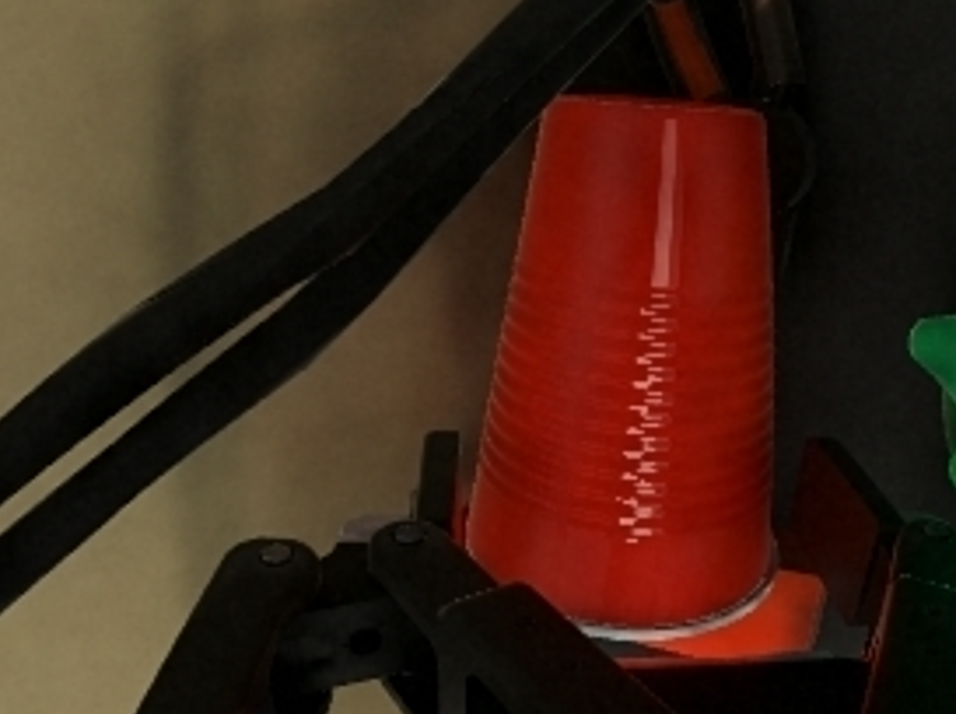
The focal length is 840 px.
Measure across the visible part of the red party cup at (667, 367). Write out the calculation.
Real size ≈ 5.6 cm
Edges: (494, 367), (773, 367)
Apparent size = 773 − 494 = 279 px
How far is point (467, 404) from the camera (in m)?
0.196
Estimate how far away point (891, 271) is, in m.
0.177
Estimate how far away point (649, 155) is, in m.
0.136
